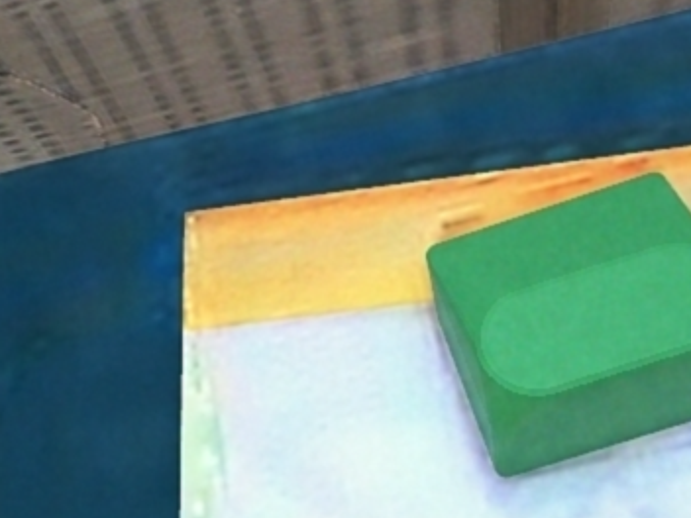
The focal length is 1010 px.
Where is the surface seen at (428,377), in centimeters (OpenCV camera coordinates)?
(2.4, 3.4, 28.8)

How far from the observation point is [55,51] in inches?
26.15

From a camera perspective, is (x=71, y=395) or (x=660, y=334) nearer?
(x=660, y=334)

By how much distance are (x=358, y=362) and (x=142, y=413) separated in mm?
67

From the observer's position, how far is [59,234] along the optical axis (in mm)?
337

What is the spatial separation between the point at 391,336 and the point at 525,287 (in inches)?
2.91

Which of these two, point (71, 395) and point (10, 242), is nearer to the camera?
point (71, 395)

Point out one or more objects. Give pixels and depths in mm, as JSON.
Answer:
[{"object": "green toy block", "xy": [584, 358], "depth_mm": 219}]

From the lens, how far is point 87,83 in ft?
2.27

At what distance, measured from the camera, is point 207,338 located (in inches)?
11.99

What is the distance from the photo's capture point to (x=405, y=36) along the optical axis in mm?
574

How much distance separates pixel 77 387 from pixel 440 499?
117mm

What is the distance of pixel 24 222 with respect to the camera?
341 millimetres

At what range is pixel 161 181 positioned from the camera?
34.0 centimetres

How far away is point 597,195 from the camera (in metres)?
0.26

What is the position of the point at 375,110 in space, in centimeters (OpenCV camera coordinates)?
(1.0, -5.0, 34.0)

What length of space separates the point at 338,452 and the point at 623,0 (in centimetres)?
35.0

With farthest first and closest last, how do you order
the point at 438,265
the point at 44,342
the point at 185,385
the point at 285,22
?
the point at 285,22 → the point at 44,342 → the point at 185,385 → the point at 438,265
